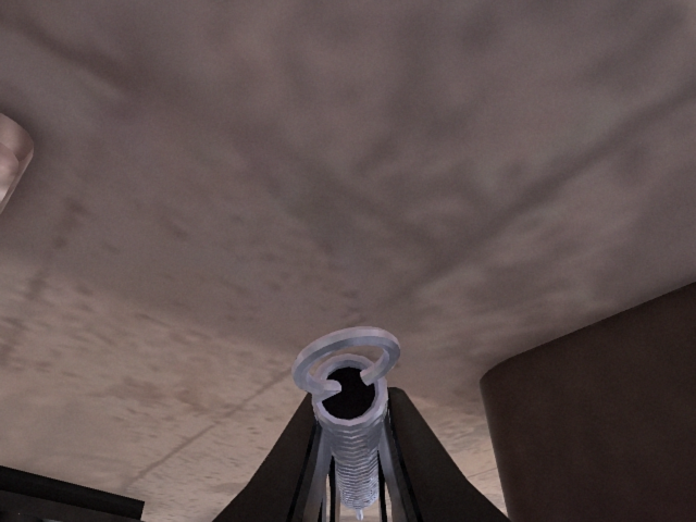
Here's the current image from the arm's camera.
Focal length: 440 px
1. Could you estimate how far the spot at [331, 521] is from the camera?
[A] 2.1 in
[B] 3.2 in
B
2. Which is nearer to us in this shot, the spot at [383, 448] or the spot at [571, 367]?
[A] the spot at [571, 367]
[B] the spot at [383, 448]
B
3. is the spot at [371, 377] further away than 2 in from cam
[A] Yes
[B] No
A
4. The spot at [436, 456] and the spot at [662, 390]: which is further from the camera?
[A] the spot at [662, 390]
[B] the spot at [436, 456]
A
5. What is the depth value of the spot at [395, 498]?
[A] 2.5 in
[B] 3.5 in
A
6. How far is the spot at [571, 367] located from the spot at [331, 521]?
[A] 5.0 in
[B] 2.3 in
A
